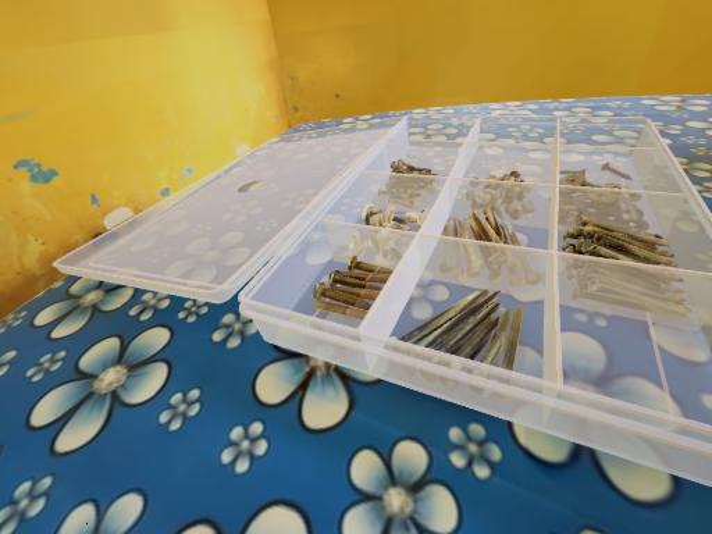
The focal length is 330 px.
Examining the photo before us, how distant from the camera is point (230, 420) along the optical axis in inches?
5.07

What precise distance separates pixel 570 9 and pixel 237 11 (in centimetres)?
106.2

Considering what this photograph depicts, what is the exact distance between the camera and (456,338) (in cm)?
12.9

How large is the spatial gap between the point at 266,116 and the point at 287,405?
1.16 m

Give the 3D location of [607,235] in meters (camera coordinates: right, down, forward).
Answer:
(0.128, -0.016, 0.167)

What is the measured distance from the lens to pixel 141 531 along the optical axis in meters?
0.10

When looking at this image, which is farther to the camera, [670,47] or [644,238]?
[670,47]

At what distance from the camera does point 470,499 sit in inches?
3.92

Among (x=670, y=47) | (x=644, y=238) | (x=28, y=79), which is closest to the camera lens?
(x=644, y=238)

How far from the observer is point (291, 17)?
3.813ft

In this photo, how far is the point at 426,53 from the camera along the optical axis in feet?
3.91

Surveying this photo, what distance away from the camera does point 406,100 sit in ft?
4.25

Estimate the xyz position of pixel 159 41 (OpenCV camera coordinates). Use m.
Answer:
(-0.368, -0.423, 0.615)

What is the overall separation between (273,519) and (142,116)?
26.42 inches

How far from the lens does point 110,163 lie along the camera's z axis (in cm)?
50.2

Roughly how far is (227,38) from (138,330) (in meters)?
0.96

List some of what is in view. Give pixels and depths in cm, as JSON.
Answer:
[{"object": "long metal fasteners", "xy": [449, 344], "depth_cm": 12.6}, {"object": "brass bolts", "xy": [363, 305], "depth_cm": 16.1}, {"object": "brass bolt", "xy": [326, 308], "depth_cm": 16.3}]

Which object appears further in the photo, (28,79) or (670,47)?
(670,47)
